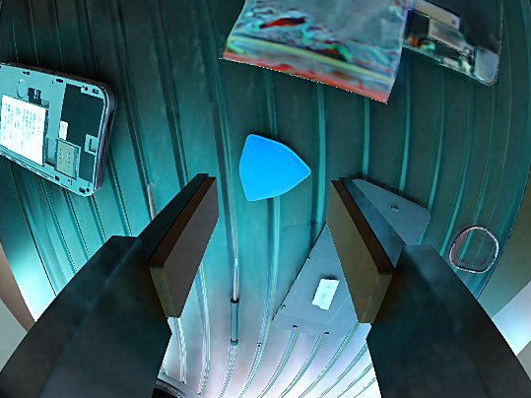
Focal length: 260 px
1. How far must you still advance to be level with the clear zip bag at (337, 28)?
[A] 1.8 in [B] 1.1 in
[B] 1.1 in
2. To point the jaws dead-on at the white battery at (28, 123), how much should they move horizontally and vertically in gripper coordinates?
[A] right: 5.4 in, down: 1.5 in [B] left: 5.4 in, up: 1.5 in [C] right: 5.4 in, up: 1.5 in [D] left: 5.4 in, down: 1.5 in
[B] left: 5.4 in, up: 1.5 in
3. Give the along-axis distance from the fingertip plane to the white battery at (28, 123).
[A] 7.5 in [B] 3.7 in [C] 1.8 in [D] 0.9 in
[D] 0.9 in
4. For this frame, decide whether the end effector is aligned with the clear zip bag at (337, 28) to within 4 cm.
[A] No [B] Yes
[A] No
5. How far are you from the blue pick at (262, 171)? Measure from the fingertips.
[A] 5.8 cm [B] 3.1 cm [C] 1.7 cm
[B] 3.1 cm
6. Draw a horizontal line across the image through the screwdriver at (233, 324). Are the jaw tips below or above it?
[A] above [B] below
[A] above
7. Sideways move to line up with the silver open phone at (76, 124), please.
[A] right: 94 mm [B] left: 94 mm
[B] left: 94 mm
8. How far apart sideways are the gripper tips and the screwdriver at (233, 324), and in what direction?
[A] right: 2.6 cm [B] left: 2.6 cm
[B] left: 2.6 cm
